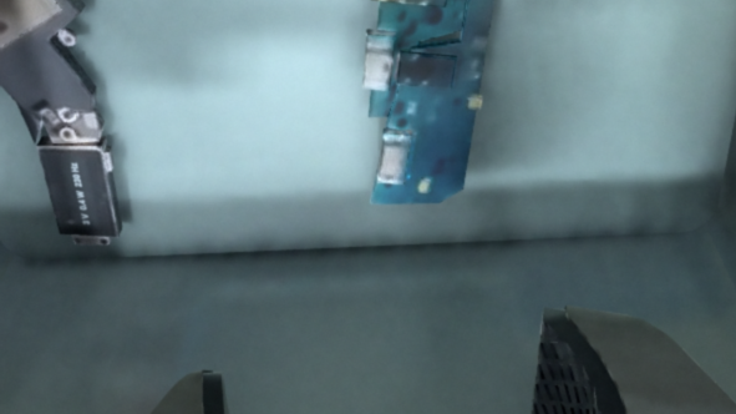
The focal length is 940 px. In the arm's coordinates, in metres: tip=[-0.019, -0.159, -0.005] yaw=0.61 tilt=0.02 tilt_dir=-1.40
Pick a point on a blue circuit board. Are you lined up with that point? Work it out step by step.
Blue circuit board: at (424, 162)
Where the gripper would land: (384, 142)
Offset right in the image ≈ 0.008 m
Offset up in the image ≈ -0.007 m
Image right, in the arm's axes = (cos(yaw), sin(yaw)) = (cos(0.61), sin(0.61)) = (0.820, 0.573)
Image up, in the arm's axes = (-sin(yaw), cos(yaw)) = (-0.573, 0.820)
Move = offset right × image right + offset up × image up = 0.008 × (0.820, 0.573) + (-0.007) × (-0.573, 0.820) = (0.011, -0.001) m
Target = tip + move = (-0.019, -0.159) + (0.011, -0.001) = (-0.008, -0.160) m
Distance to move = √(0.011² + (-0.001)²) = 0.011 m
Lined up (within 0.02 m)? 0.011 < 0.02, so yes
